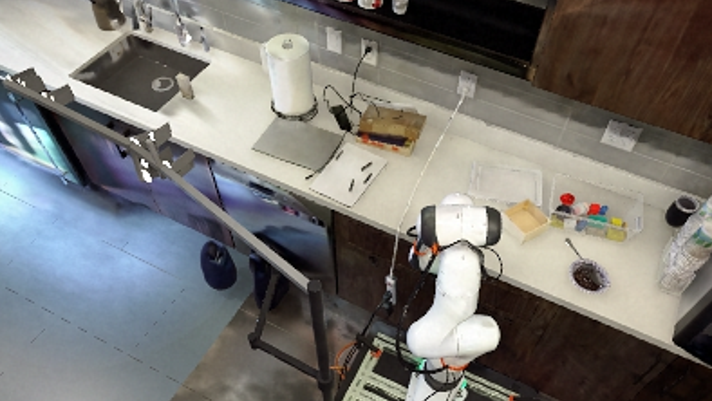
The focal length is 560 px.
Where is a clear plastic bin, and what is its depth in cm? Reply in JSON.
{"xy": [591, 190], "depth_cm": 215.7}
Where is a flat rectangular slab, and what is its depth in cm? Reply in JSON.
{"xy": [313, 154], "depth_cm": 232.0}
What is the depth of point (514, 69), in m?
1.705
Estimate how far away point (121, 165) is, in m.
2.848
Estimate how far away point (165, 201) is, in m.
2.925
